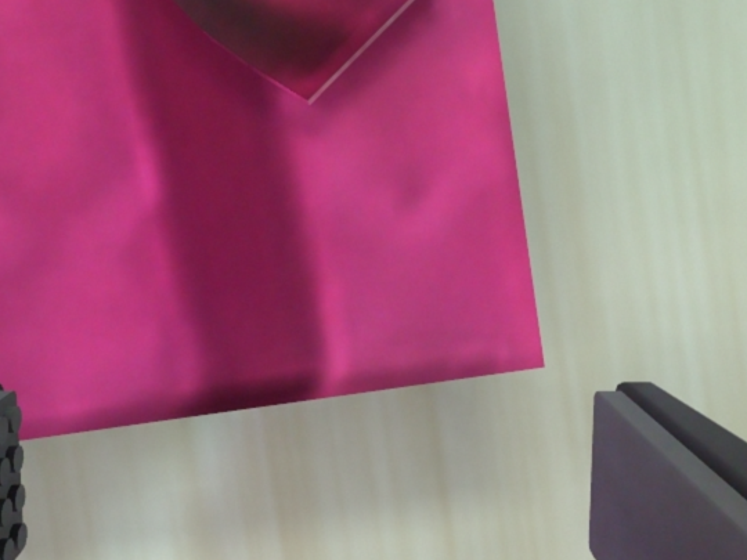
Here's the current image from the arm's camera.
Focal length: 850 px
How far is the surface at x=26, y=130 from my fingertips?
roughly 7.9 cm
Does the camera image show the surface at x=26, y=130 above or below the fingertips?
In the camera image, the surface at x=26, y=130 is above the fingertips.
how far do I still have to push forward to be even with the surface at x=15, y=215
4.1 cm or so.
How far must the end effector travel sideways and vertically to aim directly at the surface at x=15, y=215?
Jog 5.4 cm left and 2.7 cm up.
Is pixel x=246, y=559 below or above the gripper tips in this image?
Pixel x=246, y=559 appears below the gripper tips in the image.
